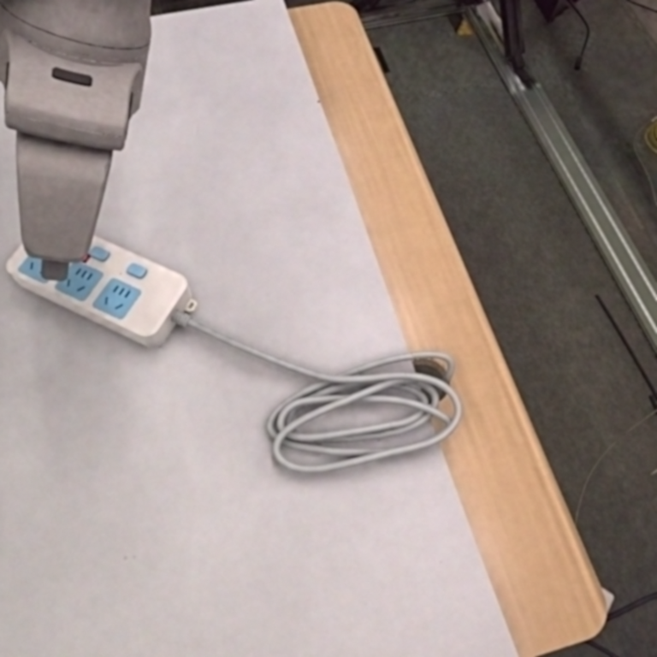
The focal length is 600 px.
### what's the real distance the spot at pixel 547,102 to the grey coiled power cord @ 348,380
About 1329 millimetres.

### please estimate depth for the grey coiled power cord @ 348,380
About 542 millimetres.

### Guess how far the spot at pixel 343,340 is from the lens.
About 583 millimetres.

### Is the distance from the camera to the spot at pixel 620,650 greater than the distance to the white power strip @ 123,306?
Yes.

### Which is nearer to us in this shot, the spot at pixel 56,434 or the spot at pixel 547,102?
The spot at pixel 56,434.

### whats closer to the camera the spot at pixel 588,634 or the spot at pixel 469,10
The spot at pixel 588,634.

